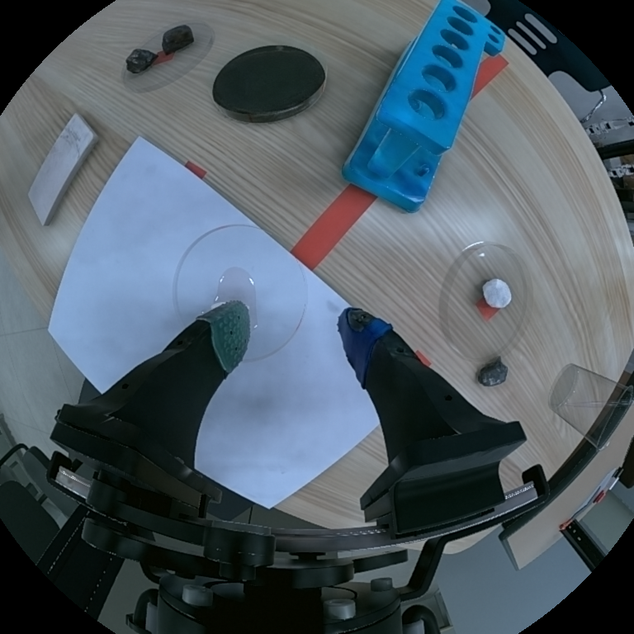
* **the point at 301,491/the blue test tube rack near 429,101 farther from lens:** point at 301,491
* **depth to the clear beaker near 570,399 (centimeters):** 17.1
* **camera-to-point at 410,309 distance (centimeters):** 17.7
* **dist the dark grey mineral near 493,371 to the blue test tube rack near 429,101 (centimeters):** 20.0
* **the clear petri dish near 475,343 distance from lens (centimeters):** 18.2
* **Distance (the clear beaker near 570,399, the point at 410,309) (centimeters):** 22.4
